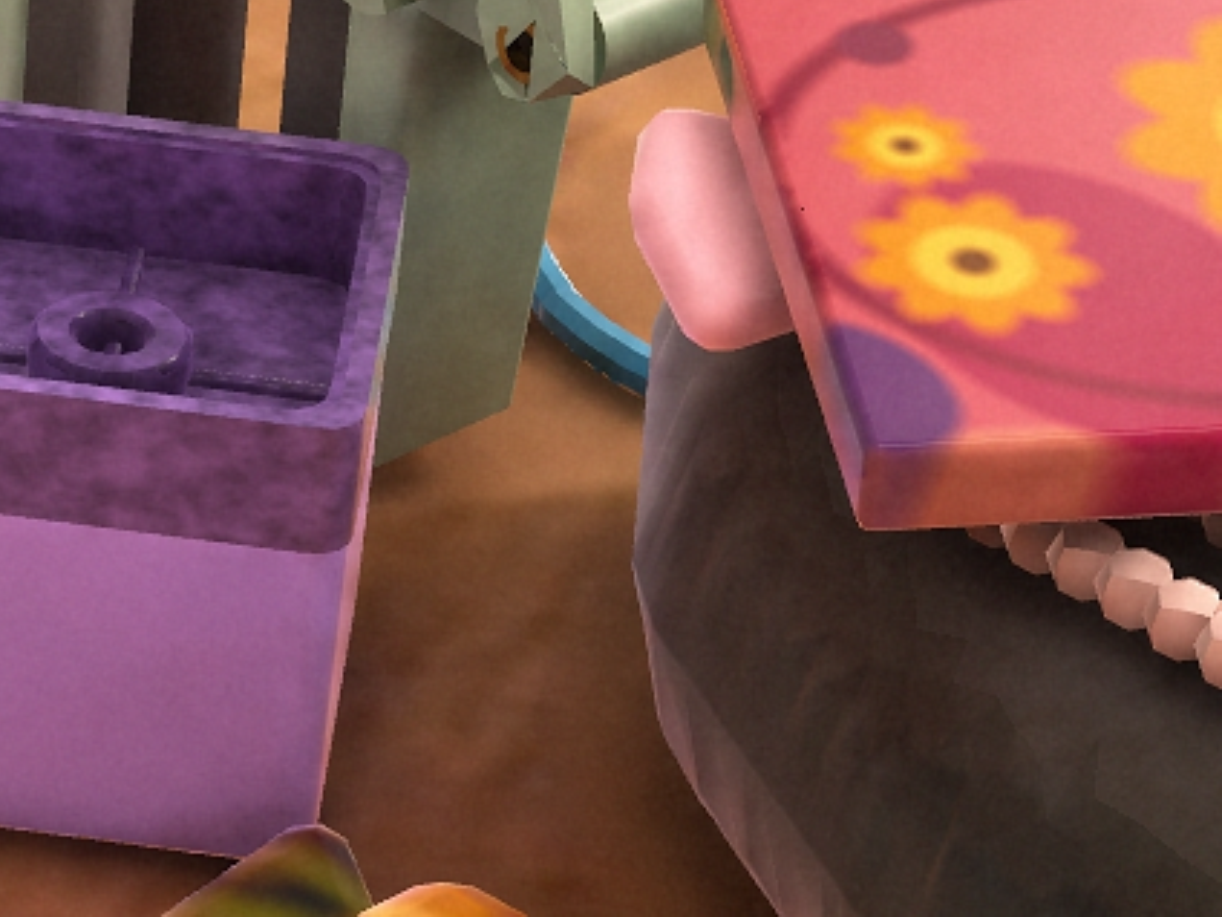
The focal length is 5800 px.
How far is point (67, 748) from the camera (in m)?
0.482
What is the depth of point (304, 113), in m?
0.515
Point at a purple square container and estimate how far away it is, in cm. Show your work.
Position in the image: (7, 304)
Edge pixels: (35, 830), (129, 115)
Size in the image = sqrt((129 - 35)**2 + (830 - 115)**2) = 721 px
Actual size ~ 6.2 cm
Distance from the camera = focal length * actual size / size in the image = 5800 * 6.2 / 721 = 49.9 cm
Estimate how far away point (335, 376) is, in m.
0.469
